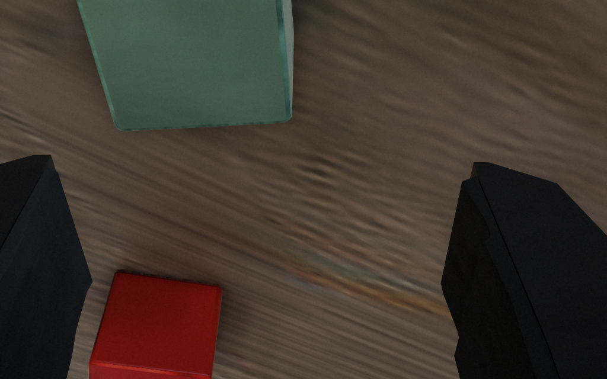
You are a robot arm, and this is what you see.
- range to point <211, 229> from gripper tips: 0.076 meters.
- point <217, 185> side relative to gripper (left/right): Left.
- approach-axis distance from the jaw tips to point <217, 185>: 0.051 meters.
- L/R of point <575, 66> w.r.t. gripper: Right.
